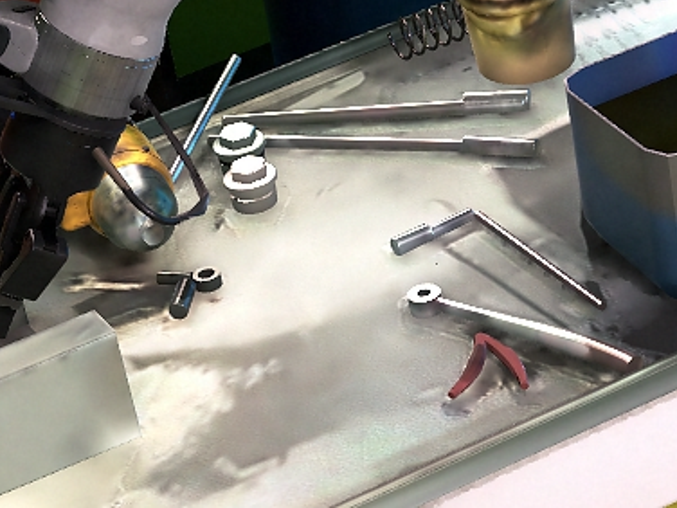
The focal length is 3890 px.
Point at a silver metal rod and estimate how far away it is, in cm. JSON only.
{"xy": [436, 145], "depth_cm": 292.2}
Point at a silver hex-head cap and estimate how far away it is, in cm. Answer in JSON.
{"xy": [245, 172], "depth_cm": 288.1}
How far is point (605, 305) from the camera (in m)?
2.705
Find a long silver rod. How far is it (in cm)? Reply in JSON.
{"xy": [503, 99], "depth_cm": 295.7}
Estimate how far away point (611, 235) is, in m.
2.748
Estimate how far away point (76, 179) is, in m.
2.634
